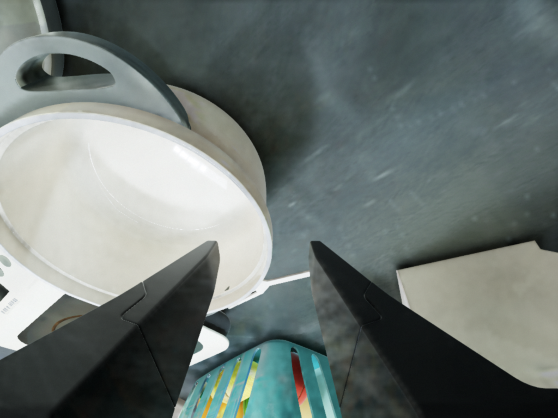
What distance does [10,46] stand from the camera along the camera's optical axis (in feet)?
0.26

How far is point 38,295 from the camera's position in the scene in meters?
0.18

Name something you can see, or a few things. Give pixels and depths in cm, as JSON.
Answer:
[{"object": "teal basket", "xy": [272, 360], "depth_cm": 26.8}]

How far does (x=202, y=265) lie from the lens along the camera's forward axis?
0.09m

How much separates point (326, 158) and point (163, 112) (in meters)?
0.09

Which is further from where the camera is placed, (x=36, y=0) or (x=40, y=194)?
(x=40, y=194)

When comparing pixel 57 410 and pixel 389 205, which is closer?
pixel 57 410

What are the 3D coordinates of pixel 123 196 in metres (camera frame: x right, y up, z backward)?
(-0.095, 0.008, -0.172)

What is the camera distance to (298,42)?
121 mm

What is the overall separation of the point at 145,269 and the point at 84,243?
36 mm

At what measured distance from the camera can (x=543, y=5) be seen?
0.368ft

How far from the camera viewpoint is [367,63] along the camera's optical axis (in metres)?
0.13

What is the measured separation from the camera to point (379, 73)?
12.9 centimetres

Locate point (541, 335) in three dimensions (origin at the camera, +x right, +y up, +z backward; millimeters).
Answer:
(145, -70, -155)

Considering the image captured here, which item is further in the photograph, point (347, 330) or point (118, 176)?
point (118, 176)

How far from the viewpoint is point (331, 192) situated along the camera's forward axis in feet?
0.57

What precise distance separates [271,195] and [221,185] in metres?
0.03

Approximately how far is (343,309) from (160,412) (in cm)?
5.2
